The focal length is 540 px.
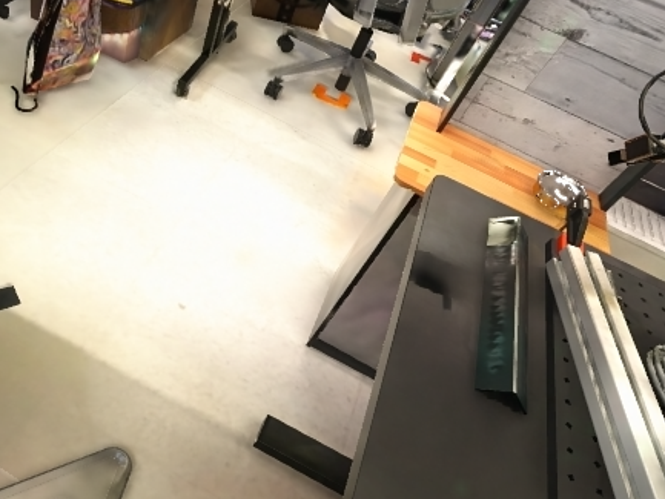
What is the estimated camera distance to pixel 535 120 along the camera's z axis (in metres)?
1.102

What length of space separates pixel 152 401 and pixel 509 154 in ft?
2.915

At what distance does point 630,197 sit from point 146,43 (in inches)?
59.80

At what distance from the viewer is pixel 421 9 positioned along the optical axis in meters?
1.725

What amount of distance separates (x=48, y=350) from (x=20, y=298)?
0.150 metres

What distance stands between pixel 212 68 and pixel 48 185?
878mm

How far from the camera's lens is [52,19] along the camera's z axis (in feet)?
4.548

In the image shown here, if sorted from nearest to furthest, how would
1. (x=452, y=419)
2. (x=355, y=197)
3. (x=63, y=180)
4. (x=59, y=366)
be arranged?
(x=452, y=419) < (x=59, y=366) < (x=63, y=180) < (x=355, y=197)

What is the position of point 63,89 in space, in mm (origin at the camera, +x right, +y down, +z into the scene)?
(-870, -519, 1614)

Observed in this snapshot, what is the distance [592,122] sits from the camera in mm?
1081

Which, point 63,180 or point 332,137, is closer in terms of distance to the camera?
point 63,180

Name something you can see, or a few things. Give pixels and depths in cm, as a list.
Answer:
- office chair (393,0): 174.8 cm
- silver pot lid (553,183): 106.9 cm
- standing desk (223,0): 174.7 cm

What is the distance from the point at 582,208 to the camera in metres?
0.749

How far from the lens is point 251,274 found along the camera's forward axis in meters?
1.445

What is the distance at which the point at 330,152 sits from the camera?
192.4 centimetres

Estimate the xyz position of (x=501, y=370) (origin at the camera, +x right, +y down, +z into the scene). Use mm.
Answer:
(153, 113, 556)

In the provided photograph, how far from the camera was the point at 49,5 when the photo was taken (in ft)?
4.383

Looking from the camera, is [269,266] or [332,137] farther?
[332,137]
